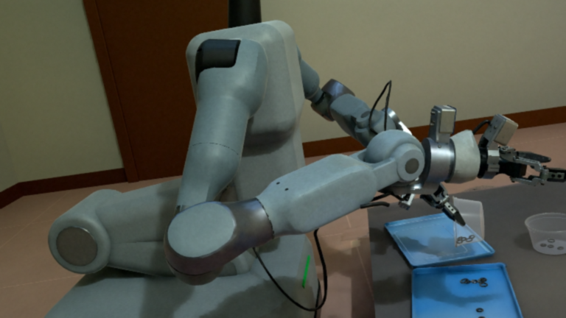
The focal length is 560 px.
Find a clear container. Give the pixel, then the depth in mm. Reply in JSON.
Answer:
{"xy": [476, 213], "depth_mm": 1283}

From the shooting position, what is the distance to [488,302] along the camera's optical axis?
114.7cm

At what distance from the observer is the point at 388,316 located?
1163 mm

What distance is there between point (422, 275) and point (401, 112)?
194.0cm

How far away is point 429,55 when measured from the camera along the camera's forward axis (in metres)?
3.040

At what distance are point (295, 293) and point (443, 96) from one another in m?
2.166

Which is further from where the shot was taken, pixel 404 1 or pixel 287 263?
pixel 404 1

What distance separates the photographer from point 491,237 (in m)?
1.442

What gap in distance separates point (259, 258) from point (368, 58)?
2.092m

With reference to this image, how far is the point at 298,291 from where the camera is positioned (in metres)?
1.221

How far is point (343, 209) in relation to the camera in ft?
2.843

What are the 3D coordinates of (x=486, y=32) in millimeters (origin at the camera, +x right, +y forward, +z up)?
(1076, 2974, 674)

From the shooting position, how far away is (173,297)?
1196 mm

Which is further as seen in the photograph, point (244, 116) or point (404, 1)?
point (404, 1)

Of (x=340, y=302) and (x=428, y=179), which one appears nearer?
(x=428, y=179)

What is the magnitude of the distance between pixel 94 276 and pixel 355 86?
6.779 ft

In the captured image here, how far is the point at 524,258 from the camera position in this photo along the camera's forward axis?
1.304m

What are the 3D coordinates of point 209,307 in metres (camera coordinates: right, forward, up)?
(-0.149, 1.138, -0.301)
